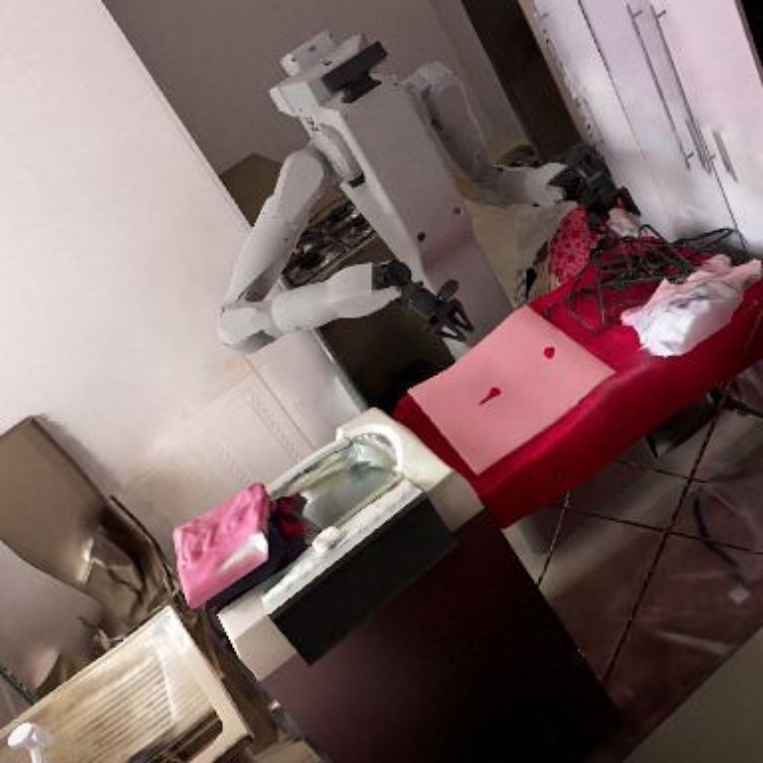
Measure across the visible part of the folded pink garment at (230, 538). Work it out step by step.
Real span ≈ 23.5 cm
Edge pixels: (179, 573), (275, 508)
Span in pixels = √((275 − 179)² + (573 − 508)²) = 116 px
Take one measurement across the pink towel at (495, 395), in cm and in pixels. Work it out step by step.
Real span ≈ 38.8 cm
Edge pixels: (443, 434), (571, 340)
Span in pixels = √((571 − 443)² + (434 − 340)²) = 159 px
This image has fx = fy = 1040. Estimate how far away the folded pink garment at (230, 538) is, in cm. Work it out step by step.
Depth = focal length × real span / span in pixels = 1040 × 23.5 / 116 = 210.7 cm
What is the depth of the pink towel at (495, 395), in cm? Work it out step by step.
Depth = focal length × real span / span in pixels = 1040 × 38.8 / 159 = 253.8 cm
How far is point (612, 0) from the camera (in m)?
2.510
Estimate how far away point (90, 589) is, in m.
3.044
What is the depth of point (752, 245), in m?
2.697
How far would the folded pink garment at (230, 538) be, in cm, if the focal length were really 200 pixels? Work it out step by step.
Depth = focal length × real span / span in pixels = 200 × 23.5 / 116 = 40.5 cm
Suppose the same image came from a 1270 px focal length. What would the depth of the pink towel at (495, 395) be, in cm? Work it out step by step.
Depth = focal length × real span / span in pixels = 1270 × 38.8 / 159 = 309.9 cm
